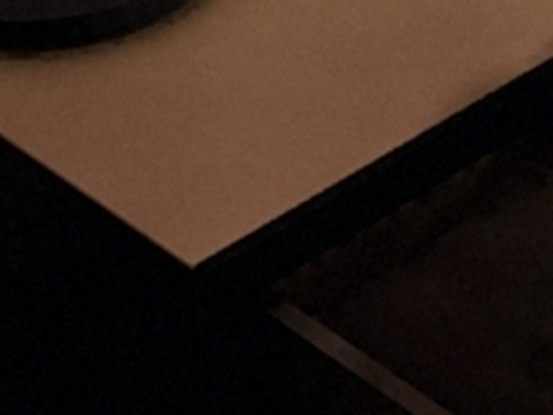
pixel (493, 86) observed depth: 1079 mm
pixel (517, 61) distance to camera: 1092 mm
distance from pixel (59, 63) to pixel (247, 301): 134 mm
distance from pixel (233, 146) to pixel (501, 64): 119 mm
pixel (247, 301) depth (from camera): 1066 mm
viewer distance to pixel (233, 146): 1058 mm
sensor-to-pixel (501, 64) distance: 1091 mm
